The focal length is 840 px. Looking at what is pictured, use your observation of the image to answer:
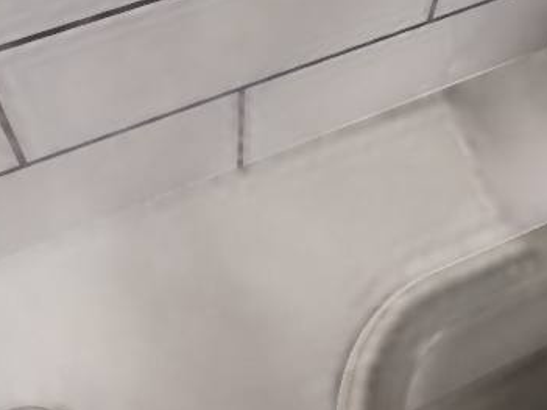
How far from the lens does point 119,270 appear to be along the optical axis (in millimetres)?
201

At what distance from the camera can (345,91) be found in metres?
0.206

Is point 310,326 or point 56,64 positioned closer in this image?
point 56,64

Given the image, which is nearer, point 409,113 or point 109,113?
point 109,113

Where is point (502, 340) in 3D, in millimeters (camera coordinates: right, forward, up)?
(61, 226, -36)

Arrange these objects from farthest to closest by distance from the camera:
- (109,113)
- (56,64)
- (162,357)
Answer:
(162,357)
(109,113)
(56,64)

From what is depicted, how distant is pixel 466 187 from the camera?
216 mm

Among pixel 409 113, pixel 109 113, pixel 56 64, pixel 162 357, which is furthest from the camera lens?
pixel 409 113

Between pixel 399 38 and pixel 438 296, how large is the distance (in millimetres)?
61

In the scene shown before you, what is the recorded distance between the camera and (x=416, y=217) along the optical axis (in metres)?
0.212

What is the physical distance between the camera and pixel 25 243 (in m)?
0.200

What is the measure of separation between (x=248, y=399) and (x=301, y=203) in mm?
51

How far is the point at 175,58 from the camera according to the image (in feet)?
0.538

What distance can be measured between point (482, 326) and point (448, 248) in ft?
0.067

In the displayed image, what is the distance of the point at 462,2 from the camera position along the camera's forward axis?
0.195 m

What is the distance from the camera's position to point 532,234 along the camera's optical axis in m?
0.206

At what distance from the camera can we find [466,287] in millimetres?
198

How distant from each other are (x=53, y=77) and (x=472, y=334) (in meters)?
0.118

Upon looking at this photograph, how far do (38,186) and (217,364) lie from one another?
0.186 feet

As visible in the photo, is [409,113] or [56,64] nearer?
[56,64]

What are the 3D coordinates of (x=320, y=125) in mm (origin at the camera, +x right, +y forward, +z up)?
(12, 216, 21)

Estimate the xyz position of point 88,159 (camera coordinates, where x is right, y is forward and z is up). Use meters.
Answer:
(-0.040, 0.181, 0.010)

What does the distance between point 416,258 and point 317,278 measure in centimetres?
2.5
